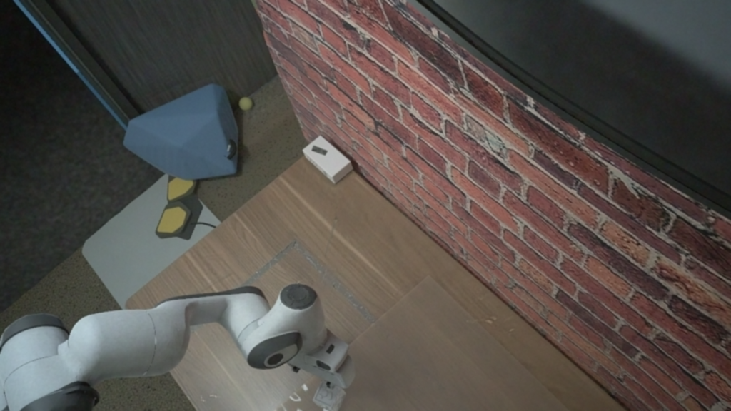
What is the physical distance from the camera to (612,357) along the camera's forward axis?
133.7 centimetres

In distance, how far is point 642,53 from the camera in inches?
66.03

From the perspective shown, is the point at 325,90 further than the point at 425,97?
Yes

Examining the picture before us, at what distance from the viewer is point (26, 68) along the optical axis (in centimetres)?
236.4

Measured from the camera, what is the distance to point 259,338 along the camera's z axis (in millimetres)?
1224

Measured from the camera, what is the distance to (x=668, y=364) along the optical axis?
1.155 metres

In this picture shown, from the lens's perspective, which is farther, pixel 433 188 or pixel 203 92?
pixel 203 92

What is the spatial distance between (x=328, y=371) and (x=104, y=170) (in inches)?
75.05

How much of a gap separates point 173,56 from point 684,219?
2.457m

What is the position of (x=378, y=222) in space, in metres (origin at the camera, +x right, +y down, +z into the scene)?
(0.036, 0.048, 1.780)

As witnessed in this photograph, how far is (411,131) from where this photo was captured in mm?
1390

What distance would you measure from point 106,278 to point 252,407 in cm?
157.7

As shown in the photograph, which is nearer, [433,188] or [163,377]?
[433,188]

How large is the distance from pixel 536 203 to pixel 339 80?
0.609 m

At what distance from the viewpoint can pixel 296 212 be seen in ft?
6.065

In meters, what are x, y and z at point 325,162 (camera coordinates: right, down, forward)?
(-0.113, -0.123, 1.867)

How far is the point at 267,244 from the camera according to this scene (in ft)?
5.953
